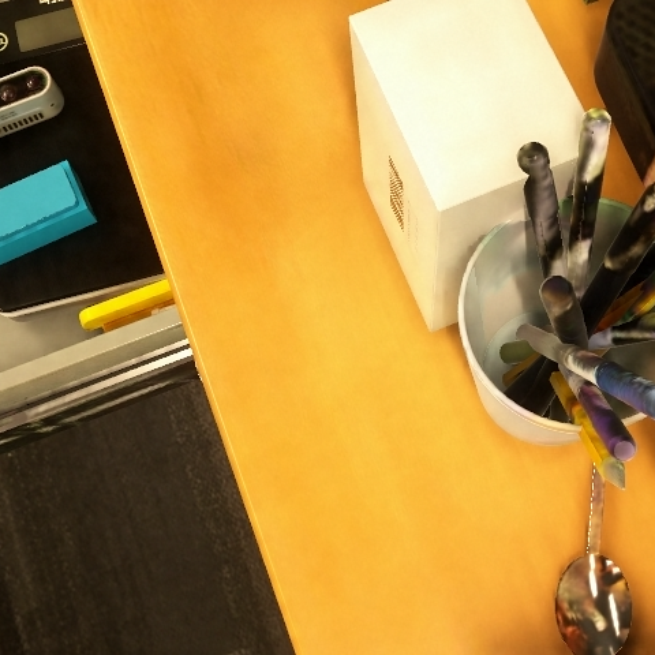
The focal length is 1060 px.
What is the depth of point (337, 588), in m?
0.407
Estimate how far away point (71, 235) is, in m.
0.590
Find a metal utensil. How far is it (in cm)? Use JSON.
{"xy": [586, 580], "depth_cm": 40.2}
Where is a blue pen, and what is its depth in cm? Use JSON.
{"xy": [607, 380], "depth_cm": 30.7}
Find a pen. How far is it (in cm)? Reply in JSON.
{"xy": [598, 141], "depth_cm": 31.1}
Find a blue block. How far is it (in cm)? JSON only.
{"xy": [62, 195], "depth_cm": 57.1}
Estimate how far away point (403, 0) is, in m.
0.337
